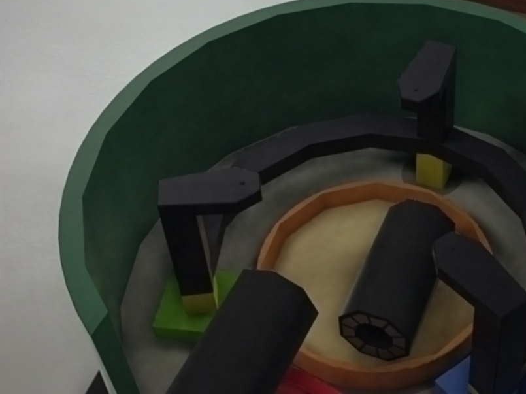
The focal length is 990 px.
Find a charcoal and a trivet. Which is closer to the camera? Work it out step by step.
Charcoal: at (282, 320), depth: about 23.9 cm
Trivet: at (205, 204), depth: about 27.4 cm
Compare the depths: 23.9 < 27.4
Closer: charcoal
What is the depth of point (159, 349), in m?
0.310
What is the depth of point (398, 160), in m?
0.362
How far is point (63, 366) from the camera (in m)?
0.369
